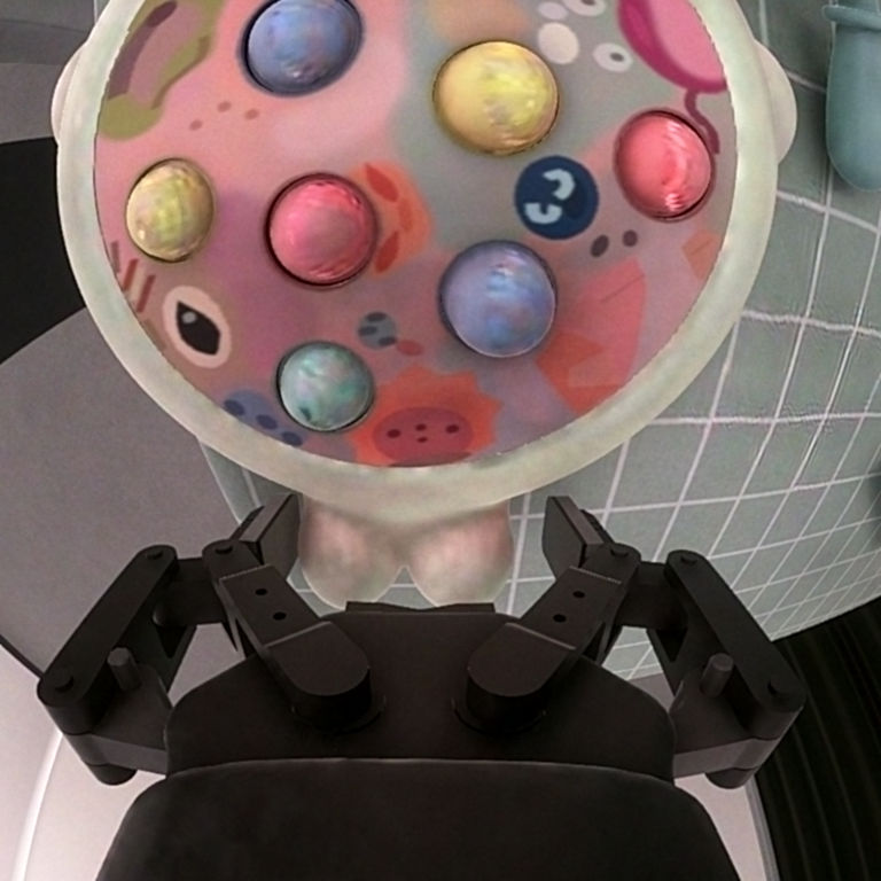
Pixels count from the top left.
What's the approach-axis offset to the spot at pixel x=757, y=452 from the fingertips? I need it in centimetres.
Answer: 1.8
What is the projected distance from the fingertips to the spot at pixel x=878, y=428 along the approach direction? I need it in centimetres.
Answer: 1.1
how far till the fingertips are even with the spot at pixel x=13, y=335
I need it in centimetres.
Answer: 5.8
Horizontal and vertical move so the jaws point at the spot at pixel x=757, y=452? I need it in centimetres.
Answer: 15.8 to the right, then 1.5 up
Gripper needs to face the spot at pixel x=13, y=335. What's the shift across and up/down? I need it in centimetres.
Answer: 26.4 to the left, then 8.2 up
